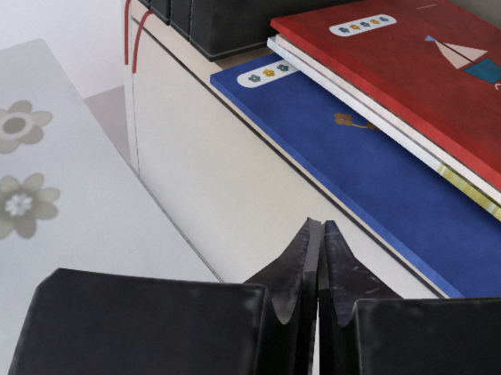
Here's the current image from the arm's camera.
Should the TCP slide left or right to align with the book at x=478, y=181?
Right, I think.
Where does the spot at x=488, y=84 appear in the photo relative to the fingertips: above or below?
In the photo, the spot at x=488, y=84 is above the fingertips.
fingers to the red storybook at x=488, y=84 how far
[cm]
roughly 14.1 centimeters
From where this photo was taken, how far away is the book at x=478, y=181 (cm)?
Around 18.3 centimeters.
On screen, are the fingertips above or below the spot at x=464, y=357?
The fingertips appear above the spot at x=464, y=357 in the image.
